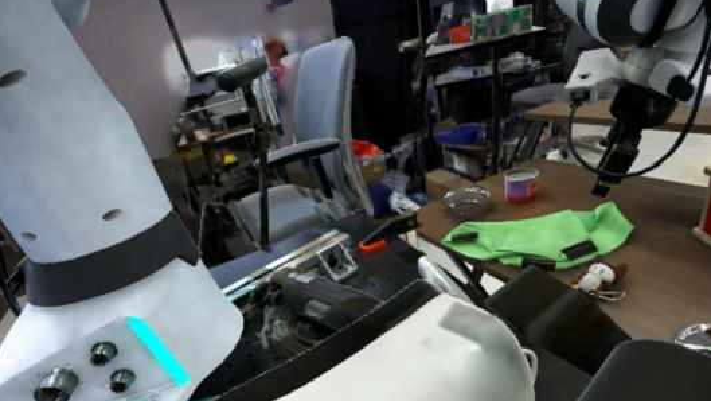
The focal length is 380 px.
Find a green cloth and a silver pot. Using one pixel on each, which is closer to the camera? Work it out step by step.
Green cloth: pixel (540, 241), depth ≈ 63.7 cm
Silver pot: pixel (471, 201), depth ≈ 85.5 cm
Comparison: 63.7 < 85.5
Answer: green cloth
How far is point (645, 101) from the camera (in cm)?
49.7
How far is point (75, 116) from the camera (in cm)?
24.9
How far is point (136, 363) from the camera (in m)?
0.310
